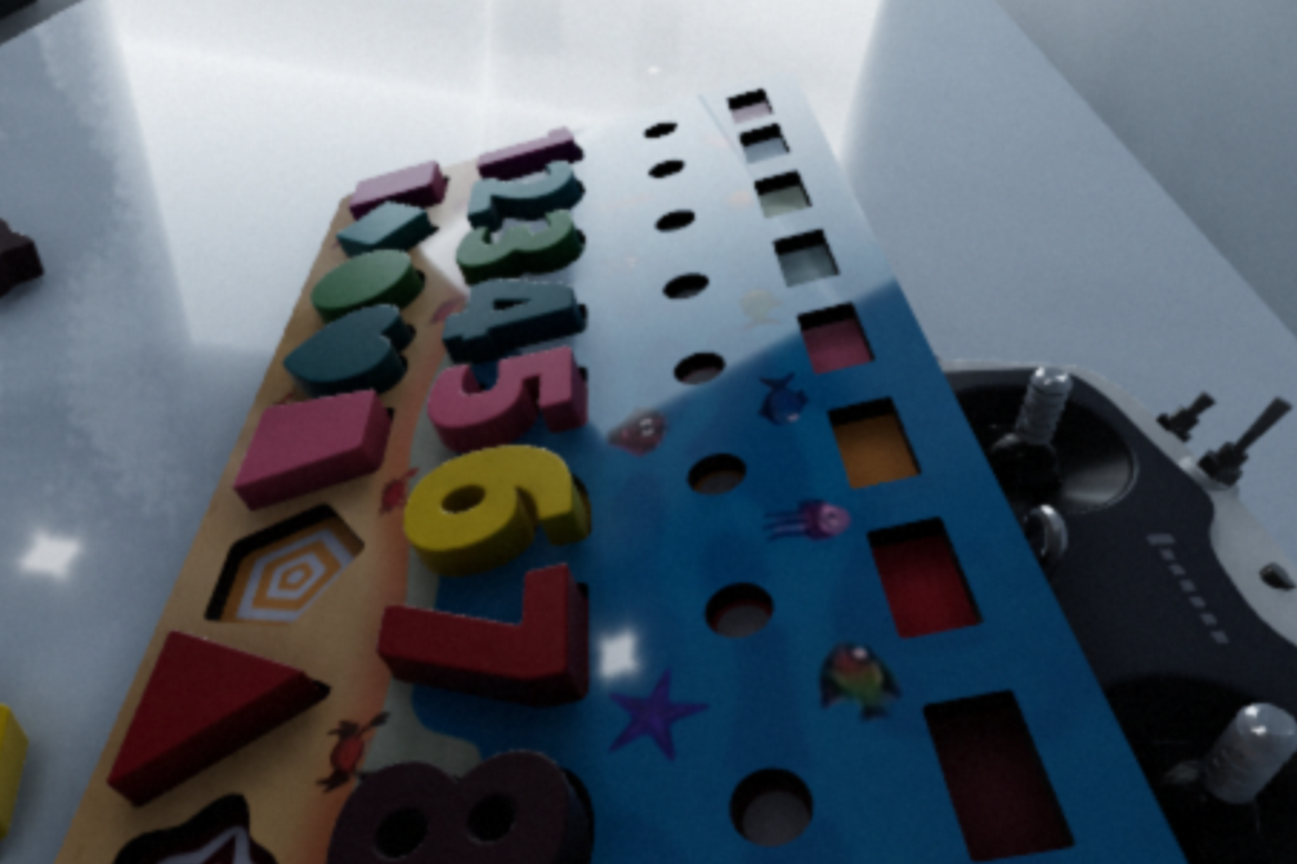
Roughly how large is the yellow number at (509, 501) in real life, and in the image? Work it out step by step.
Actual span ≈ 3.6 cm
Endpoints: (406, 536), (573, 480)
Apparent span = sqrt((573 - 406)^2 + (536 - 480)^2) = 176 px
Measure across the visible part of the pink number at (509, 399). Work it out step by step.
Actual span ≈ 3.8 cm
Endpoints: (428, 416), (584, 385)
Apparent span = sqrt((584 - 428)^2 + (416 - 385)^2) = 159 px
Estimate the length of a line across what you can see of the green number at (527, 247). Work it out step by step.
Actual span ≈ 3.7 cm
Endpoints: (456, 263), (578, 236)
Apparent span = sqrt((578 - 456)^2 + (263 - 236)^2) = 125 px
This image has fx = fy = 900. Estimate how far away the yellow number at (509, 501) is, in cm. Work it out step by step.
Depth = focal length * actual span / apparent span = 900 * 3.6 / 176 = 18.4 cm
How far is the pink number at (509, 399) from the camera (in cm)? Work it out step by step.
Depth = focal length * actual span / apparent span = 900 * 3.8 / 159 = 21.5 cm
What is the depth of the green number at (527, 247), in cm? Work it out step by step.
Depth = focal length * actual span / apparent span = 900 * 3.7 / 125 = 26.6 cm
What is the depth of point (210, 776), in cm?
16.3
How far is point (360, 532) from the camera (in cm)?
20.1
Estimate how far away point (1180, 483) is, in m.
0.197
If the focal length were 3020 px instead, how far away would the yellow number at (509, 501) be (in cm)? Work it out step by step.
Depth = focal length * actual span / apparent span = 3020 * 3.6 / 176 = 61.8 cm
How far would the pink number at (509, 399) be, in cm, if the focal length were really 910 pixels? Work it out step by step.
Depth = focal length * actual span / apparent span = 910 * 3.8 / 159 = 21.7 cm
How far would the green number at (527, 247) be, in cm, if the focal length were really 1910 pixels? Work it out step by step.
Depth = focal length * actual span / apparent span = 1910 * 3.7 / 125 = 56.5 cm
